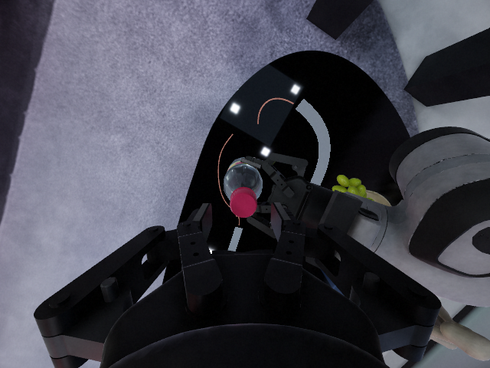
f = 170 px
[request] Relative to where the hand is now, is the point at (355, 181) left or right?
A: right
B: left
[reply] A
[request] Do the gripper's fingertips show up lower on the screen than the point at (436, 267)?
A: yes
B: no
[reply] B
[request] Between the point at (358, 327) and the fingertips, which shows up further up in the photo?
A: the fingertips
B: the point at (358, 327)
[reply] A
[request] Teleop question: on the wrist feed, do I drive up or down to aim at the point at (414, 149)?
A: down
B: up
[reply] B
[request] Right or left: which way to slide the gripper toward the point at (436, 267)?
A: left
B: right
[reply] B
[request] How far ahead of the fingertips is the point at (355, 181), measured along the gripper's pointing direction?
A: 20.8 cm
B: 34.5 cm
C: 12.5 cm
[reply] A
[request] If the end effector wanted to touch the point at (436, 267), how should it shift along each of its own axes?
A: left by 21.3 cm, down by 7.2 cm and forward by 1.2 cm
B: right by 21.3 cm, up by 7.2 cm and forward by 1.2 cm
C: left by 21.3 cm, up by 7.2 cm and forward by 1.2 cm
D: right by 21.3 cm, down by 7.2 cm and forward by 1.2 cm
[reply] D
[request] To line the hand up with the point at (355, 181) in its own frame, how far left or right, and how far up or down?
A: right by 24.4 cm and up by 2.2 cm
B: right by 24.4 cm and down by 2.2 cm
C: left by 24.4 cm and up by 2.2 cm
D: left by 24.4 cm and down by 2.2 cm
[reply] B
